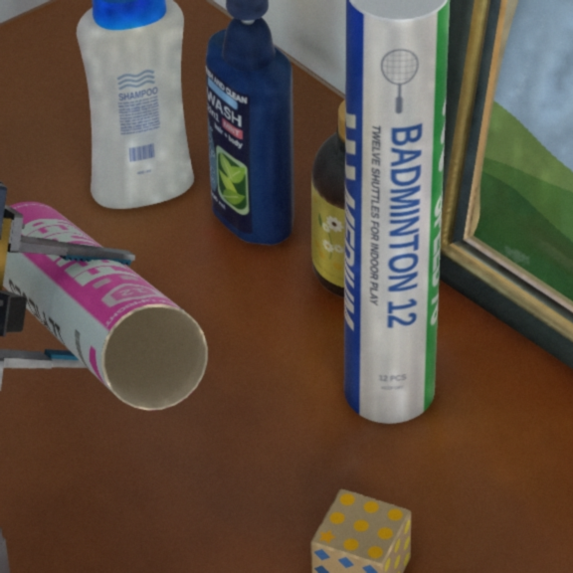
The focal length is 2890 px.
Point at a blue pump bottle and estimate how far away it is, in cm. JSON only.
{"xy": [264, 132], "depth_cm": 220.0}
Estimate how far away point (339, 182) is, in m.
2.168
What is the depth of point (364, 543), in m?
2.017
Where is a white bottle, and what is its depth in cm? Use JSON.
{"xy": [126, 147], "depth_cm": 226.9}
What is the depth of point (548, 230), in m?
2.176
